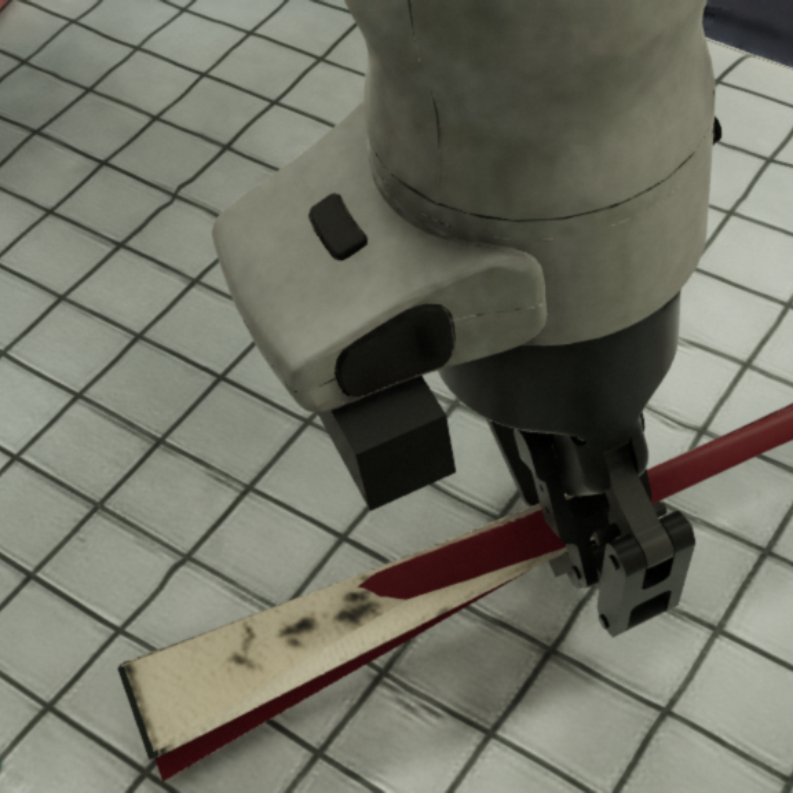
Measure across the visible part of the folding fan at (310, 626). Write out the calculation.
Real span ≈ 13.9 cm
Edges: (137, 725), (501, 517)
Span in the image = sqrt((501 - 137)^2 + (725 - 517)^2) = 419 px
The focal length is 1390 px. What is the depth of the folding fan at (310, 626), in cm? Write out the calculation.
Distance from the camera = focal length * real span / span in the image = 1390 * 13.9 / 419 = 46.1 cm
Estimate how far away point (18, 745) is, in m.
0.495
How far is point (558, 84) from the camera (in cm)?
29.4
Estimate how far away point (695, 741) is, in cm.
47.4
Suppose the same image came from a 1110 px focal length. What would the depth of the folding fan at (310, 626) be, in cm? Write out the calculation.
Distance from the camera = focal length * real span / span in the image = 1110 * 13.9 / 419 = 36.8 cm
